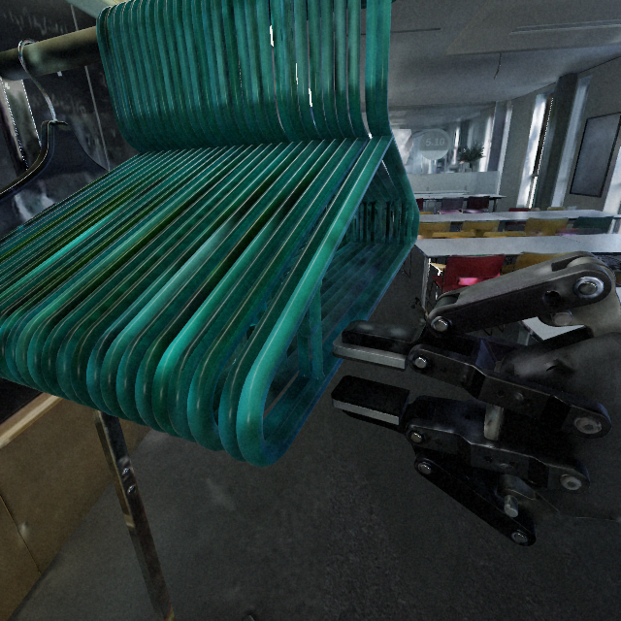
Straight-line distance, the surface at (150, 129) to the teal hanger @ (250, 407): 0.29 meters.
Depth-wise, of the surface at (169, 165) and the clothes rack @ (135, 523), the nearer is the surface at (169, 165).
From the lens, the surface at (150, 129) is about 0.30 meters away.
In this image, the depth of the teal hanger @ (250, 407) is roughly 0.11 meters.
When the surface at (453, 325) and the surface at (257, 18) are compared by distance to the camera, the closer is the surface at (453, 325).
The distance between the camera and the surface at (452, 468) comes out to 0.16 meters.
